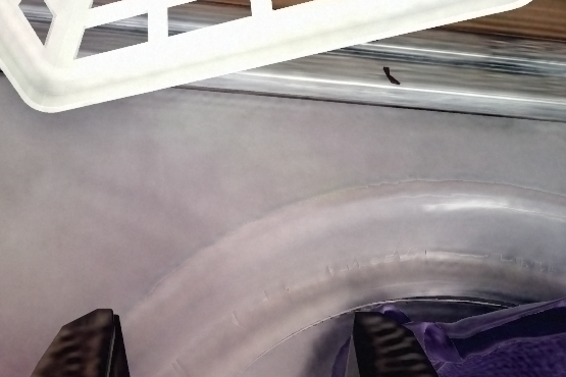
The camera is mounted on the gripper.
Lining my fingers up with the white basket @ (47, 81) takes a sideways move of 6.0 centimetres to the left.
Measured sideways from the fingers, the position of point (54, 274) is 5.2 centimetres to the left.
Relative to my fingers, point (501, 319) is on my right.
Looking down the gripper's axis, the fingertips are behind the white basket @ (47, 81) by 8.9 centimetres.
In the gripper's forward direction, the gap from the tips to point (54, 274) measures 4.2 centimetres.
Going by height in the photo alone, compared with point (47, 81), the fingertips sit lower.
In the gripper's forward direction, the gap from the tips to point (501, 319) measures 5.8 centimetres.
